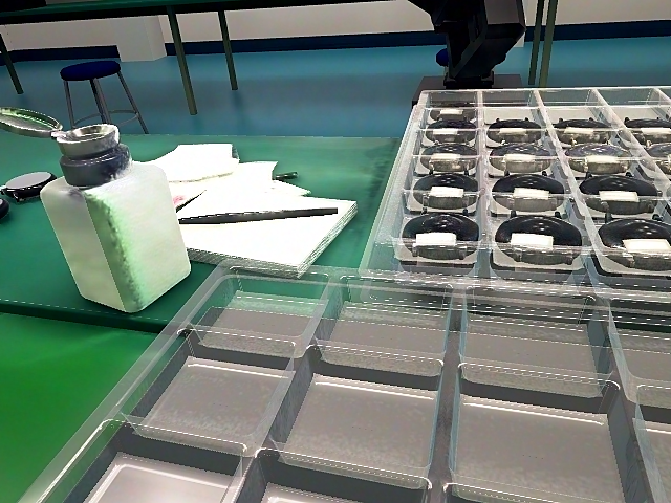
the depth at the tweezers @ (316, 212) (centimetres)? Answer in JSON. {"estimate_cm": 36.3}
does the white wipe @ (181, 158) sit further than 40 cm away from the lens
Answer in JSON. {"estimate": true}
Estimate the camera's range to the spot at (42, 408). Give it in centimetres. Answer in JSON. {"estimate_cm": 25.0}
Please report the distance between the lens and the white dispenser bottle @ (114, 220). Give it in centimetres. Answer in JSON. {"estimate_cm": 26.8}
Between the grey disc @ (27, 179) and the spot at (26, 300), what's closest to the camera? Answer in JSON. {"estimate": "spot at (26, 300)"}
